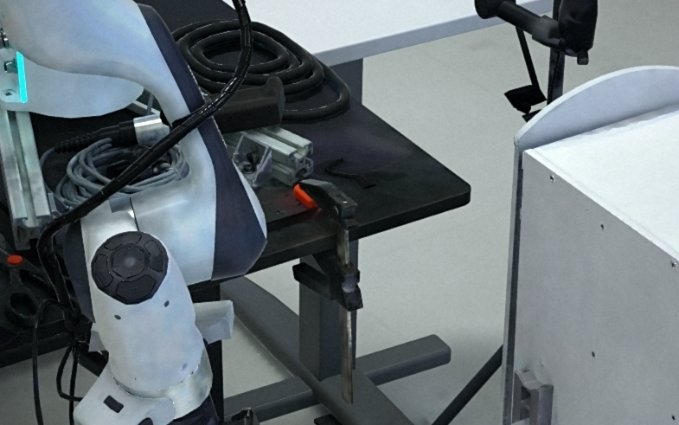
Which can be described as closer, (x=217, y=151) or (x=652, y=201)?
(x=217, y=151)

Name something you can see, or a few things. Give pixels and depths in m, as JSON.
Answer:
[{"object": "black scissors", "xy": [16, 288], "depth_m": 2.516}]

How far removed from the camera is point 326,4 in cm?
325.3

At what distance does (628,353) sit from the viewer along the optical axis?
8.087 ft

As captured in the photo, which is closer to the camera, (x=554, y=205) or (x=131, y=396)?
(x=131, y=396)

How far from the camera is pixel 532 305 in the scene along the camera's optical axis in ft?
8.519

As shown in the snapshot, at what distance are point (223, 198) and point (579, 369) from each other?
47.5cm

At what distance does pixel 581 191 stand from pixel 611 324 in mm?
135

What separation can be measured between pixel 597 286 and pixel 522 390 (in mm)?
195

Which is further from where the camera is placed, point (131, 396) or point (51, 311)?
point (51, 311)

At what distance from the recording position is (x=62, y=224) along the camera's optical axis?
2289 millimetres

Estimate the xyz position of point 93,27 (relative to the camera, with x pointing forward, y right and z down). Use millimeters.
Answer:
(2224, -217, -163)

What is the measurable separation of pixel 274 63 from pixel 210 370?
686 millimetres

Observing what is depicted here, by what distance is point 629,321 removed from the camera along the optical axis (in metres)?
2.449

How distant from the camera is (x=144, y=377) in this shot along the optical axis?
2.256 metres

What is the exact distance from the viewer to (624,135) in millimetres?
2564

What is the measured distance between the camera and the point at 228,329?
2.368 m

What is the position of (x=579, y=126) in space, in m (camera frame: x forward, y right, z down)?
(2.573, 0.245, -0.088)
